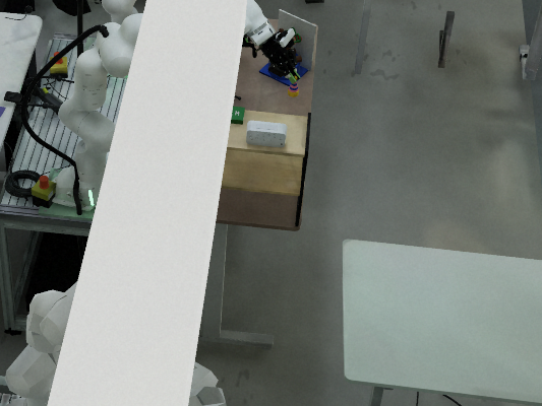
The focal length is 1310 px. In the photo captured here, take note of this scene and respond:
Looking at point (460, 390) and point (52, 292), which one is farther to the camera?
point (460, 390)

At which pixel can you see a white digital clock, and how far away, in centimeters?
(261, 137), 433.5 centimeters

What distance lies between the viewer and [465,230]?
5.848 meters

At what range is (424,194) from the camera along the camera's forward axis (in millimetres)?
5999

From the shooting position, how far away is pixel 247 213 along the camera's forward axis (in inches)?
181.65

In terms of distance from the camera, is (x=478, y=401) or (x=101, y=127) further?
(x=478, y=401)

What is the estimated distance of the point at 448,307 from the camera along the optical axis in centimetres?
439.2

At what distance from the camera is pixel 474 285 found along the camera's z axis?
446.9 centimetres

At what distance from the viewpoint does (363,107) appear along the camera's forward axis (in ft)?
21.040

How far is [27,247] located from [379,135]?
1.809 m

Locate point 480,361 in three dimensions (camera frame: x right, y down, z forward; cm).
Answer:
(67.6, 51.3, 423.3)

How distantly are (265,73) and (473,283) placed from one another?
1.266 metres

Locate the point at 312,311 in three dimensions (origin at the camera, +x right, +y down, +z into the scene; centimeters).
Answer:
(17.3, 45.0, 544.7)

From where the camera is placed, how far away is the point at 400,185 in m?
6.031

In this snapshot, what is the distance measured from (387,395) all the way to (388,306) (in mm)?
891

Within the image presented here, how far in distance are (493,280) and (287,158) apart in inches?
32.60

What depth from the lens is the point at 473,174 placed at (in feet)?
20.081

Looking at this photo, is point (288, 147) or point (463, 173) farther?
point (463, 173)
